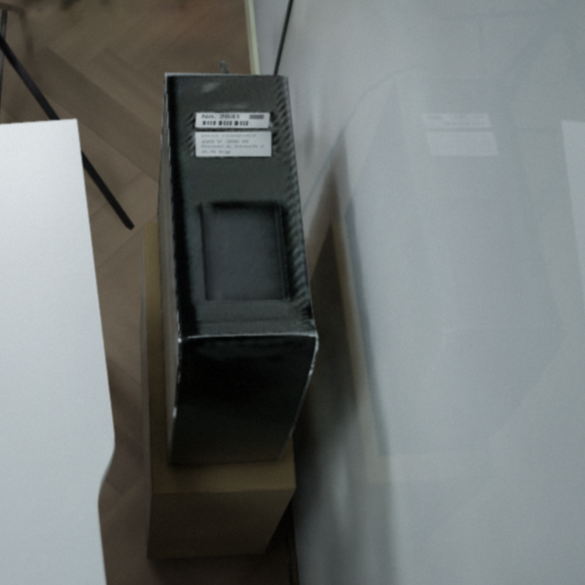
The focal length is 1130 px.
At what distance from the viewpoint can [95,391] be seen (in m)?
1.415

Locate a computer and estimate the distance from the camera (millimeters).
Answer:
(230, 316), 1371 millimeters

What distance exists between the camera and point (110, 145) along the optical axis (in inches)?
94.22

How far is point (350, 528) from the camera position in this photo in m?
1.590

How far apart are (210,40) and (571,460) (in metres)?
1.889

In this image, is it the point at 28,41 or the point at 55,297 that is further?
the point at 28,41

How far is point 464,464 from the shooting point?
107.2cm

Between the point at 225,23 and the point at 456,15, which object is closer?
the point at 456,15

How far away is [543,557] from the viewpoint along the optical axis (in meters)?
0.880

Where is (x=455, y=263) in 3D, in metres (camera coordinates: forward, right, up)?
(1.084, 0.156, 0.028)

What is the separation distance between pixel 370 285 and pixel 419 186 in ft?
0.844

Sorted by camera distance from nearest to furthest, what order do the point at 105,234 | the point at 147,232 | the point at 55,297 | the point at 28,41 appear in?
1. the point at 55,297
2. the point at 147,232
3. the point at 105,234
4. the point at 28,41

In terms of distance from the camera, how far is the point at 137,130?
2417 millimetres

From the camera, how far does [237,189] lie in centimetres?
145.5

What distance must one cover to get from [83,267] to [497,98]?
0.702 m

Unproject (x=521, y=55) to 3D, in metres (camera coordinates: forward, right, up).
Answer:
(0.901, 0.183, 0.188)

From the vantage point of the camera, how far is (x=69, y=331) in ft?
4.735

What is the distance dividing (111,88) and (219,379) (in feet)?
4.016
